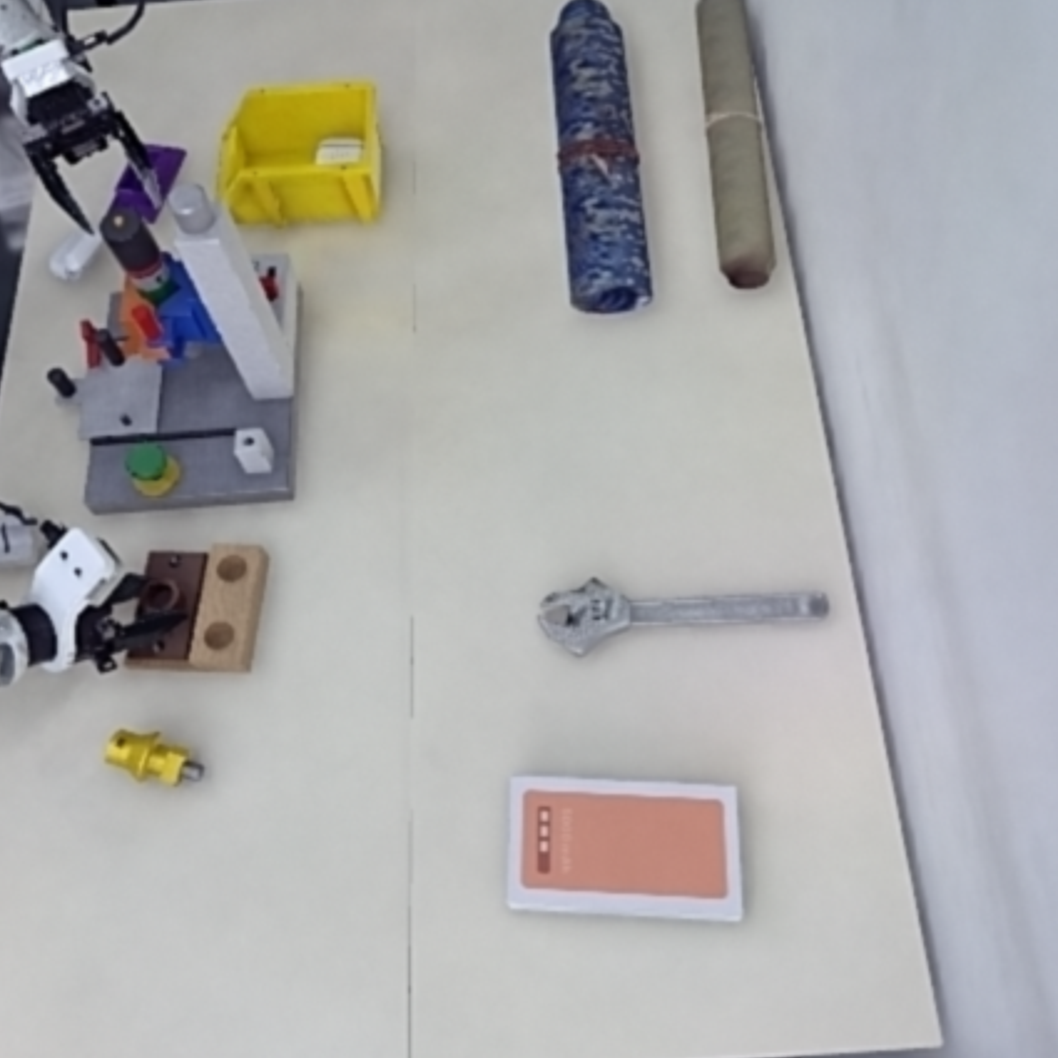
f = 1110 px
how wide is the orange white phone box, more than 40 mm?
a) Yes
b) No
a)
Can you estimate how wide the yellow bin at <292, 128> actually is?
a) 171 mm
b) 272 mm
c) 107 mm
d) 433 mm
a)
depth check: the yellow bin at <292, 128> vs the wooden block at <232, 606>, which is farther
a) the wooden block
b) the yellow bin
b)
